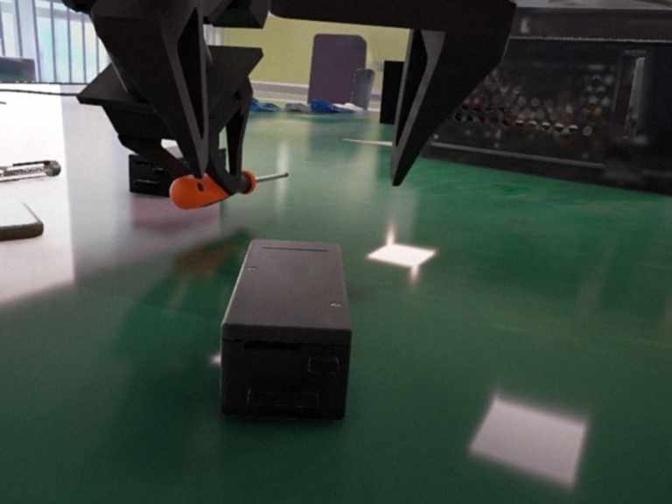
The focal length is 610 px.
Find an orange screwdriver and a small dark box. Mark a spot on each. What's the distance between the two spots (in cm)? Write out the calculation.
Orange screwdriver: pixel (184, 189), depth ≈ 40.6 cm
Small dark box: pixel (280, 387), depth ≈ 20.0 cm
Gap across the image ≈ 12.0 cm
Depth gap = 40.6 - 20.0 = 20.6 cm
Total distance = √(gap across the image² + depth gap²) = √(12.0² + 20.6²) = 23.8 cm
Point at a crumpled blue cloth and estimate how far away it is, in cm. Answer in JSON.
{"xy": [333, 108], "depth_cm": 167.1}
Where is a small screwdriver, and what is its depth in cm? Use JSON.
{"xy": [5, 171], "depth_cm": 52.6}
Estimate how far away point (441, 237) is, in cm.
45.2
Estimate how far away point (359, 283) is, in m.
0.341
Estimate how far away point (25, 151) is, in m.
0.701
